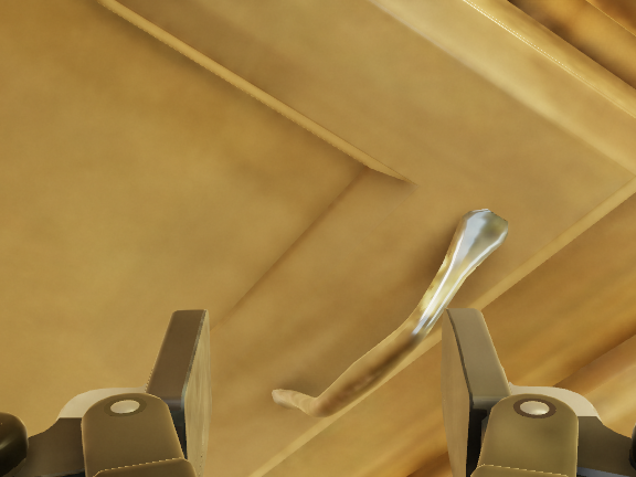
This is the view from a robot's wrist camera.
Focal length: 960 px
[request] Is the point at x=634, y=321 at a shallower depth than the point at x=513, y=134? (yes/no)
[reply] no
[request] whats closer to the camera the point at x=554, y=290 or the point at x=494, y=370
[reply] The point at x=494, y=370, it seems.
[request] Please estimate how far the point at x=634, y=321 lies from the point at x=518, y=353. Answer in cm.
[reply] I get 4.1 centimetres.
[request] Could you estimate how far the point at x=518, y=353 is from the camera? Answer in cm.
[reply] About 32.6 centimetres from the camera.
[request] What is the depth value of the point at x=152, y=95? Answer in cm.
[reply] Approximately 26.1 centimetres.
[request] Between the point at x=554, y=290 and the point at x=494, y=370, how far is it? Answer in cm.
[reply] approx 16.0 centimetres
